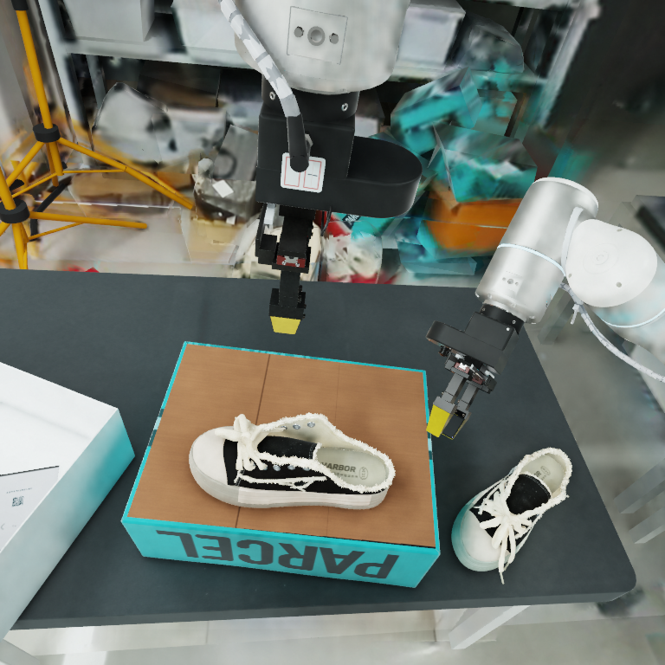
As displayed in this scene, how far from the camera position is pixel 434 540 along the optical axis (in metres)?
0.645

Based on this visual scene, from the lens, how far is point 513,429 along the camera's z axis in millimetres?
954

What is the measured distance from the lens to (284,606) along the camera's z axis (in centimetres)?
70.7

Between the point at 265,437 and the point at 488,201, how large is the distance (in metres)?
1.769

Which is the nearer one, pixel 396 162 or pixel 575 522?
pixel 396 162

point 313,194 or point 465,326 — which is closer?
point 313,194

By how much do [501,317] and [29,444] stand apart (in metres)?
0.772

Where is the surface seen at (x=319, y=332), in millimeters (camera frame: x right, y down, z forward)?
(-27, 1, 1066)

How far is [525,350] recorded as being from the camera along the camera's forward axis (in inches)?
43.31

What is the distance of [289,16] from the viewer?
0.250 meters

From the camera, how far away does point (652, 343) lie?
623 mm

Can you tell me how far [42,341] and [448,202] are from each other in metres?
1.607

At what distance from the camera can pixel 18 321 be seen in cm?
99.5

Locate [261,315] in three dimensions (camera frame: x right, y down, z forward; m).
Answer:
(-0.155, -0.037, 1.081)

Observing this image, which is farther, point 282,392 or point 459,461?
point 459,461

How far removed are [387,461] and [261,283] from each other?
0.613 m

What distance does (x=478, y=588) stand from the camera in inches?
29.62
